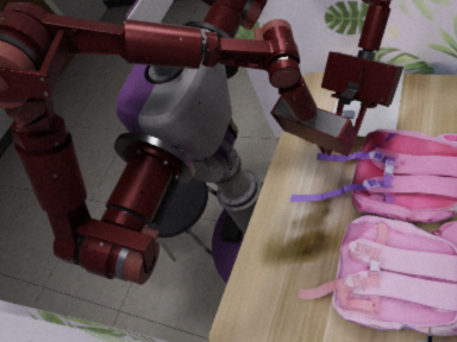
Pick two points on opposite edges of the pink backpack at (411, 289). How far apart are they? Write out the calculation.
Actual size ≈ 24.9 cm
Opposite edges: (405, 328), (421, 229)
Apparent size = √((421 − 405)² + (328 − 229)²) = 100 px
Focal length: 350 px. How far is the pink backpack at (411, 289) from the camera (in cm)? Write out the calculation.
Depth = focal length × actual size / apparent size = 350 × 24.9 / 100 = 87.2 cm
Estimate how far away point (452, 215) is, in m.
0.887
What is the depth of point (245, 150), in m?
2.214
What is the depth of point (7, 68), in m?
0.362
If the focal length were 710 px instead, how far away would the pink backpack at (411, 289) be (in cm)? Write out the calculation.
Depth = focal length × actual size / apparent size = 710 × 24.9 / 100 = 176.8 cm
